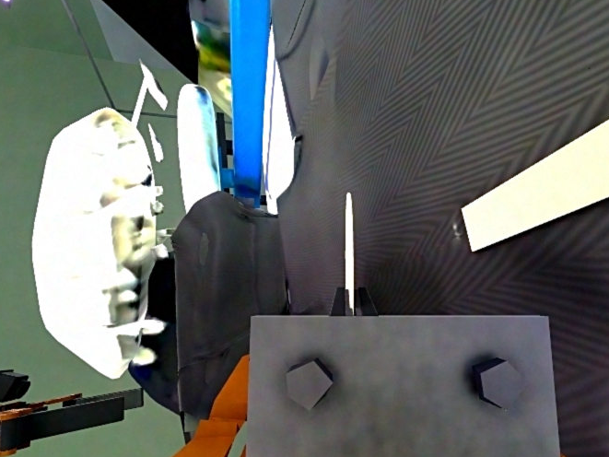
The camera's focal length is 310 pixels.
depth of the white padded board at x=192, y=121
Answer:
~29.8 in
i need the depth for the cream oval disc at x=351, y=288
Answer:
~5.0 in
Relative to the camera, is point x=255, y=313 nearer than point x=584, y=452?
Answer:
no
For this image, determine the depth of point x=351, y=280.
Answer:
~5.0 in
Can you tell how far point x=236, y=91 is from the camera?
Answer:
~28.1 in
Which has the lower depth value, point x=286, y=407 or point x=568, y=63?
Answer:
point x=286, y=407
